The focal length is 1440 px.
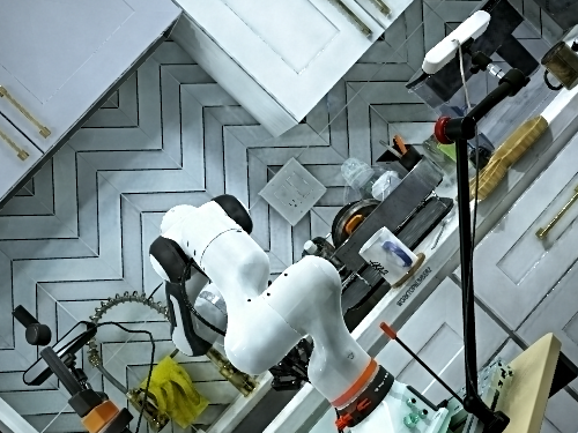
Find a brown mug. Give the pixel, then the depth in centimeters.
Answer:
(567, 67), 311.8 centimeters

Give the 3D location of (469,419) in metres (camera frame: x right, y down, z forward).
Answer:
(0.310, 0.349, 2.467)

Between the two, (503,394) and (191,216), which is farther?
(191,216)

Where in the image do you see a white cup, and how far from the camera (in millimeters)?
(388, 254), 2983 millimeters

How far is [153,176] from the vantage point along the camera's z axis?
3539 millimetres

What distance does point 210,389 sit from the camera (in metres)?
3.532

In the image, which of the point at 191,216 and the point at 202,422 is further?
the point at 202,422

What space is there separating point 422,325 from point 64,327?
0.951 metres

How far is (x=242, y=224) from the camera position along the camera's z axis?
284.9 centimetres

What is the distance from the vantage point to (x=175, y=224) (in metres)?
2.860

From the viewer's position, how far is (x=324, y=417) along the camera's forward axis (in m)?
2.945

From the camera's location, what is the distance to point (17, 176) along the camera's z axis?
316.0cm

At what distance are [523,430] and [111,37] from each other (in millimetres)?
1392

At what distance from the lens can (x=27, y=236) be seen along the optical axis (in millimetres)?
3474

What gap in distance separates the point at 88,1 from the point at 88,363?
87.6cm

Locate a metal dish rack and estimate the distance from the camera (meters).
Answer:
(424, 174), 3.164 meters

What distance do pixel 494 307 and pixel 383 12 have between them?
30.10 inches

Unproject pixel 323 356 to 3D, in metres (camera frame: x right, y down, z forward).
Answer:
(0.061, 0.251, 2.587)

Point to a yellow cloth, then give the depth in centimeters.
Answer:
[169,375], 340.9 centimeters

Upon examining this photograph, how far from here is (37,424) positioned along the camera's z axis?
11.320ft

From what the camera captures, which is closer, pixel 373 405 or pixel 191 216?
pixel 373 405
